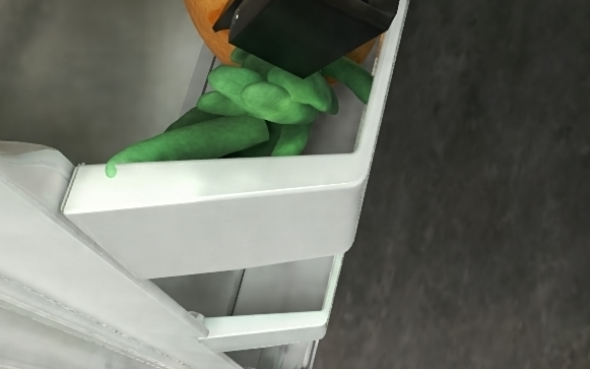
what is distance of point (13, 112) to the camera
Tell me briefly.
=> The z-distance from the camera to point (13, 112) is 33.1cm.
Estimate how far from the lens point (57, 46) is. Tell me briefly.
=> The z-distance from the camera to point (57, 46) is 34.0cm.
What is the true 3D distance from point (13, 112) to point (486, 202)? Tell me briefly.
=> The vector from point (13, 112) to point (486, 202) has a length of 98.6cm.
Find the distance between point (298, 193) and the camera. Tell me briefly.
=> The distance from the camera to point (298, 193) is 22.8cm.
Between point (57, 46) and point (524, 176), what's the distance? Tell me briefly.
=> Point (524, 176) lies at a distance from point (57, 46) of about 101.1cm.
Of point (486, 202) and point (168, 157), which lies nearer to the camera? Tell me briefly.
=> Comparing how far point (486, 202) and point (168, 157) are from the camera, the nearer is point (168, 157).
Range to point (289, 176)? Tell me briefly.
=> Point (289, 176) is at a depth of 22.8cm.
